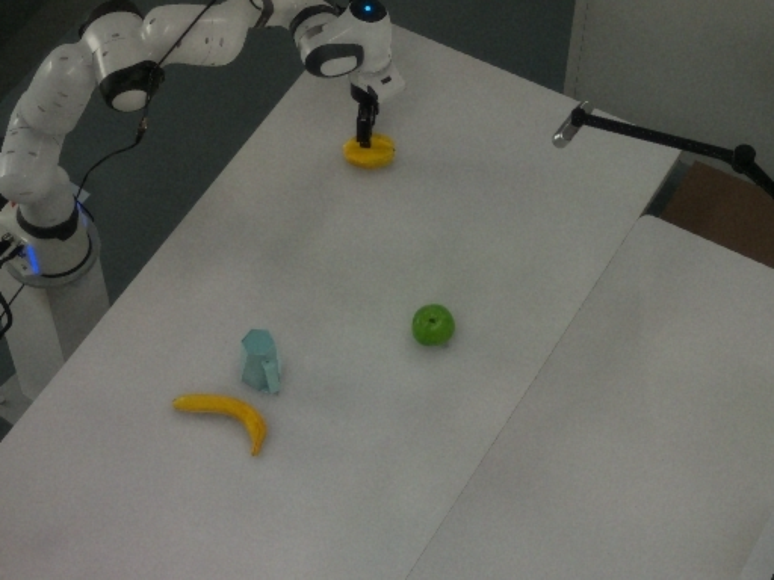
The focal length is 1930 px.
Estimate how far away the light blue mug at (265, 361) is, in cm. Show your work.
Physical size ≈ 7.6 cm
Endpoints: (240, 361), (280, 361)
Size in pixels = 280 − 240 = 40 px
Depth = focal length × physical size ÷ size in pixels = 1930 × 7.6 ÷ 40 = 366.7 cm
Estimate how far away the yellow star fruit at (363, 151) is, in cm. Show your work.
Physical size ≈ 10.7 cm
Endpoints: (343, 151), (394, 151)
Size in pixels = 394 − 343 = 51 px
Depth = focal length × physical size ÷ size in pixels = 1930 × 10.7 ÷ 51 = 404.9 cm
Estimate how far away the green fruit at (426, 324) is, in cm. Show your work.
Physical size ≈ 8.4 cm
Endpoints: (411, 324), (455, 324)
Size in pixels = 455 − 411 = 44 px
Depth = focal length × physical size ÷ size in pixels = 1930 × 8.4 ÷ 44 = 368.5 cm
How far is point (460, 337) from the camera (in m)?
3.746
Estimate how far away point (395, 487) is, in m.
3.550
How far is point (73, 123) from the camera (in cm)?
364.3
